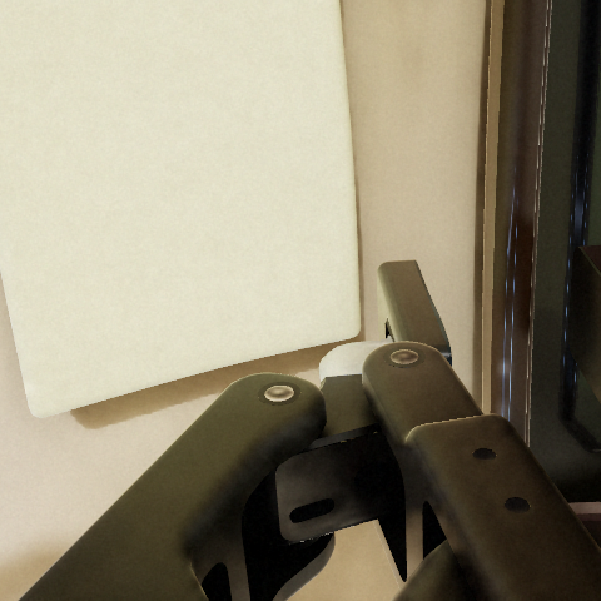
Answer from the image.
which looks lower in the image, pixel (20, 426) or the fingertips pixel (20, 426)
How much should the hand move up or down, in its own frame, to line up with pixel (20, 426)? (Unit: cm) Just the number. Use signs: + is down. 3.5
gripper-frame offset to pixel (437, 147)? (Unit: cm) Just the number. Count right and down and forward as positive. -0.5, -1.8, 3.9
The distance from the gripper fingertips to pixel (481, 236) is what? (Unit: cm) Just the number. 4.3
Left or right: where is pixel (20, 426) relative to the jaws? left
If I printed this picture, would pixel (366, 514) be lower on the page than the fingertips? yes
